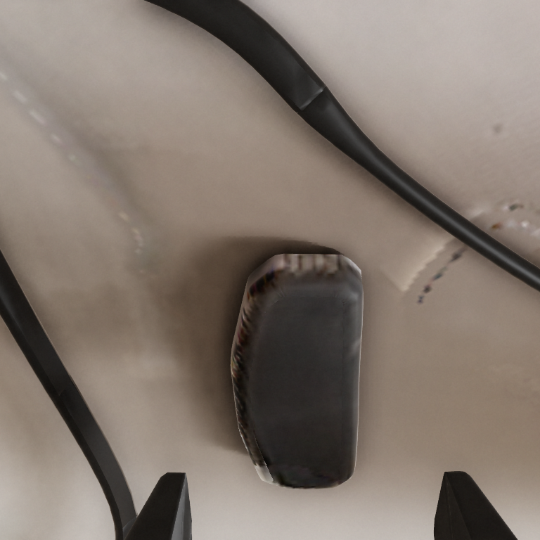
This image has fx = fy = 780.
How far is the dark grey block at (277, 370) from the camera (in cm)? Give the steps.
Actual size ≈ 2.0 cm
Edge pixels: (230, 368), (359, 374)
Apparent size = sqrt((359 - 230)^2 + (374 - 368)^2) = 129 px
Distance from the camera = focal length * actual size / apparent size = 780 * 2.0 / 129 = 12.1 cm
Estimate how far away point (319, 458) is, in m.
0.13
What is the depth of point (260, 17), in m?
0.08
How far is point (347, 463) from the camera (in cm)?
13.6
